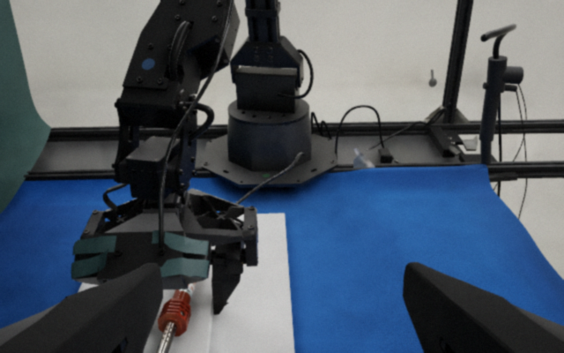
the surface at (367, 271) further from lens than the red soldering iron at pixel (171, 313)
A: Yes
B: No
A
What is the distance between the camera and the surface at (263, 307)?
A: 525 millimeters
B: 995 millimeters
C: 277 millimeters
A
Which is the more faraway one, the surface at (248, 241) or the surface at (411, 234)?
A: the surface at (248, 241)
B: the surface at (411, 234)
B
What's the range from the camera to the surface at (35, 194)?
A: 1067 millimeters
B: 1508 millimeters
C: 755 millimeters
C
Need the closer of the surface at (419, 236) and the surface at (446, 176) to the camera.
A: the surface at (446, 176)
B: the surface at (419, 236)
B
